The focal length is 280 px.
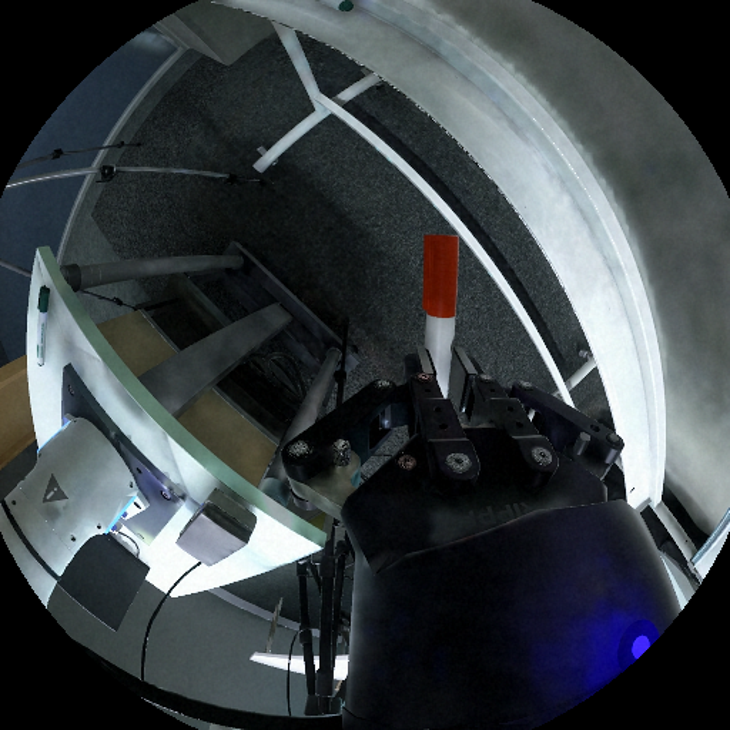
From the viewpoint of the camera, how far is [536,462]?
6.2cm

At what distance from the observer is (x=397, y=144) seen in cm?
68.6

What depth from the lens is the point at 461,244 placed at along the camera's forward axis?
2.624 ft

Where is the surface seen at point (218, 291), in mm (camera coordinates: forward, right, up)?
(892, -535, 269)

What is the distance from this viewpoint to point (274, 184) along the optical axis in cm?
74.9

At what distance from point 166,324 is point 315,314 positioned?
48.5 centimetres

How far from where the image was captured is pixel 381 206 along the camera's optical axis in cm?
77.0

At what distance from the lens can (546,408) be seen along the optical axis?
0.096 metres

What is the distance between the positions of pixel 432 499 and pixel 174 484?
348 mm

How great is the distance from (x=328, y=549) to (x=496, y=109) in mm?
658

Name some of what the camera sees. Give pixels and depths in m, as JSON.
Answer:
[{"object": "white board", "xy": [602, 264], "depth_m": 0.205}]

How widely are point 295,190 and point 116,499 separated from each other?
919mm

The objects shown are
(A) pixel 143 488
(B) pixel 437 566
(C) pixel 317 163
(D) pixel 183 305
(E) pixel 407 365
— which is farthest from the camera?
(C) pixel 317 163

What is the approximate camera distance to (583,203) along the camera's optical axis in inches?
6.81

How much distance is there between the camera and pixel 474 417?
11.4 cm

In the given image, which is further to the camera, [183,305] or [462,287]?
[462,287]

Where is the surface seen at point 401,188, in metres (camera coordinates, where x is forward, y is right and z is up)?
(0.745, 0.115, 0.555)

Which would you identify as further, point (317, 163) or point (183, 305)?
point (317, 163)
